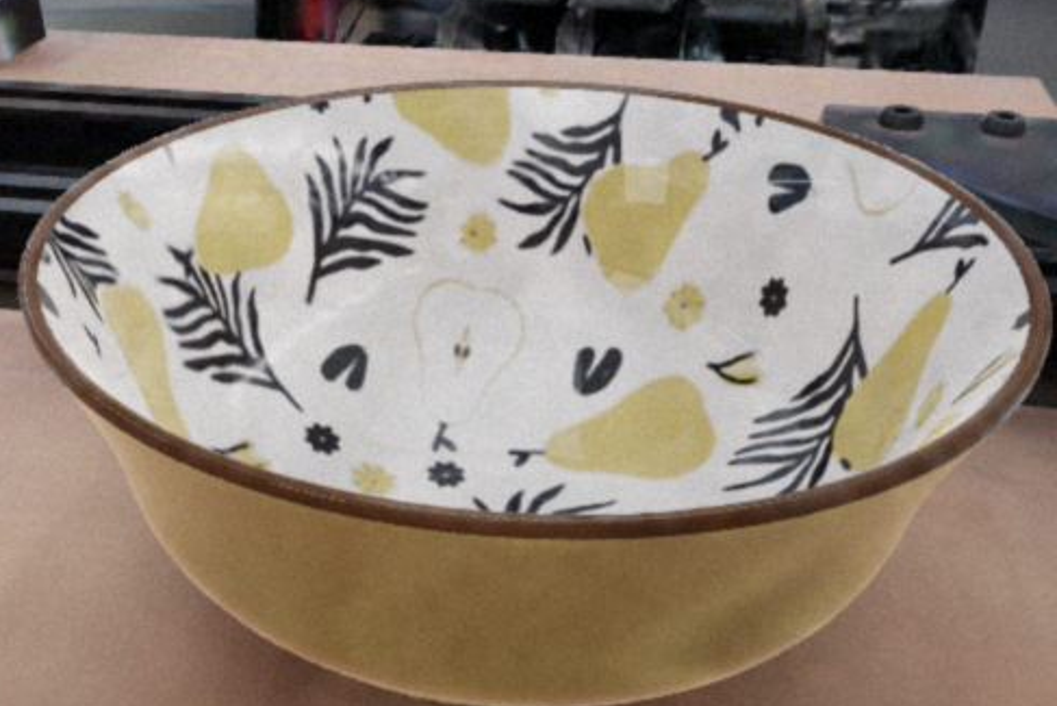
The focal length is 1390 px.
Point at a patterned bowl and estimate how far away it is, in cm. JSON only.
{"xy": [565, 433], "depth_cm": 21.2}
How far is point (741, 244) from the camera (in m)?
0.208
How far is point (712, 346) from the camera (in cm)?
21.0
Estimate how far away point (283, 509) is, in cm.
12.7
